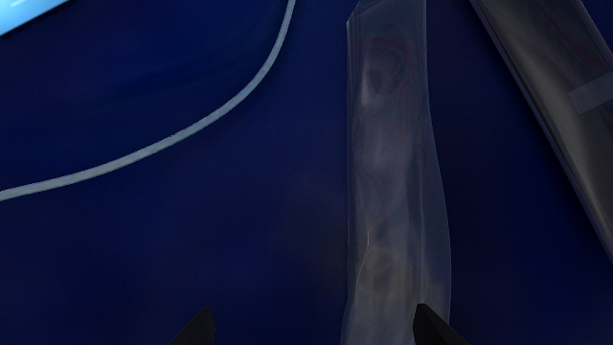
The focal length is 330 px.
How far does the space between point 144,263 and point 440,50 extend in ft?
0.667

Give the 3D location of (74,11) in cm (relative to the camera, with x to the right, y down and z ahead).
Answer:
(-13.5, -9.4, 19.4)

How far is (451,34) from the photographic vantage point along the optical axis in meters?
0.192

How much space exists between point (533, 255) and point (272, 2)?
20.3cm

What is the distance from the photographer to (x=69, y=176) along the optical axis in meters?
0.137

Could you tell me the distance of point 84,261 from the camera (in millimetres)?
182

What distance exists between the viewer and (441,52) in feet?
0.628

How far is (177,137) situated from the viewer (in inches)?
5.90

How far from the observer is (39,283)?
181 millimetres

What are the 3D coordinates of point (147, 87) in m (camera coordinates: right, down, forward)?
(-0.091, -0.048, 0.190)

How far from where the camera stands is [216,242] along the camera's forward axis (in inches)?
7.18

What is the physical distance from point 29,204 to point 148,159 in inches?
2.74

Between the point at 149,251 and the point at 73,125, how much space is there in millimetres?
84

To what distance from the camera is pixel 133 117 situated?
0.189 metres

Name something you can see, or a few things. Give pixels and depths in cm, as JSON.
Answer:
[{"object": "white cable", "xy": [136, 154], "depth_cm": 14.4}]
